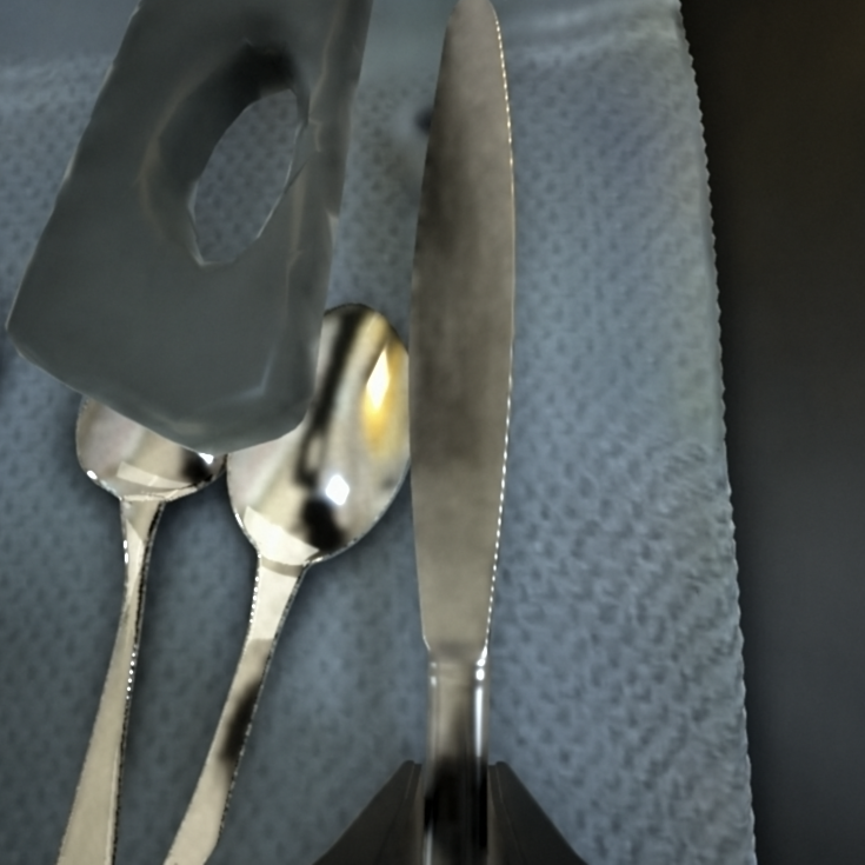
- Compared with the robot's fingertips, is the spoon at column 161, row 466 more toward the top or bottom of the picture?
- Top.
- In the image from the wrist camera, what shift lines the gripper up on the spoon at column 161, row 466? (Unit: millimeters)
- 59 millimeters to the left, then 14 millimeters up.
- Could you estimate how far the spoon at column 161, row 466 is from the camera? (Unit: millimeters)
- 154 millimeters.
